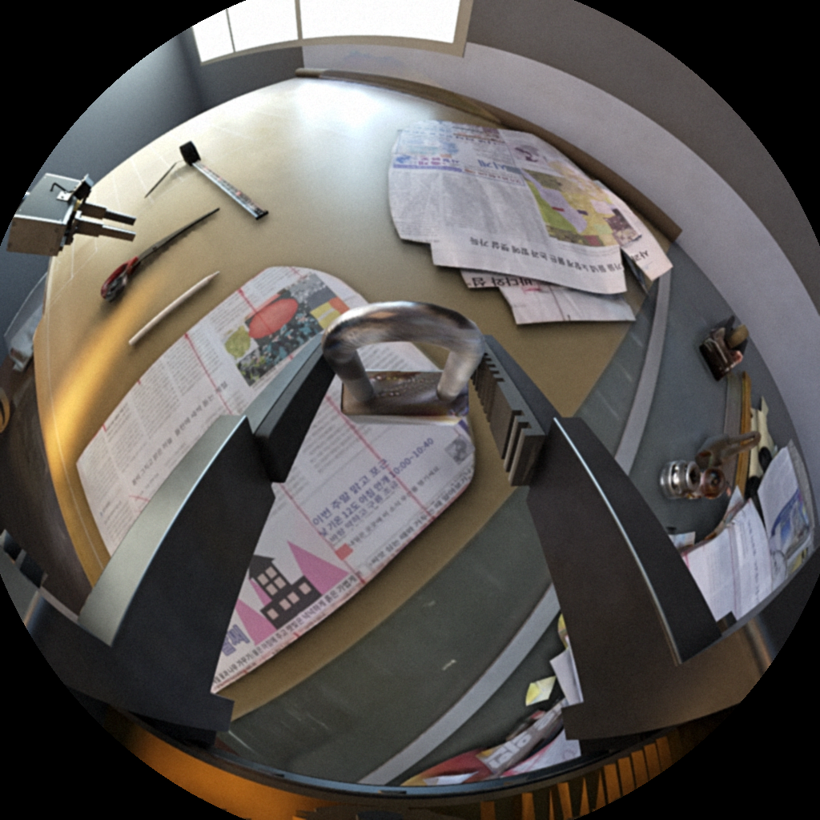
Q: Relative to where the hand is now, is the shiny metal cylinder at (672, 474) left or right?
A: right
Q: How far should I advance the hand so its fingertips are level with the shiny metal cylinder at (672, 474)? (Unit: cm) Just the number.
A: 7.5
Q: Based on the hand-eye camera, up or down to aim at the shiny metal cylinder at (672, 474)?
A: down
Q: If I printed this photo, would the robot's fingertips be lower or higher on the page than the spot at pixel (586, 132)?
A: lower
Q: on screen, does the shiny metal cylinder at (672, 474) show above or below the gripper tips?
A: below
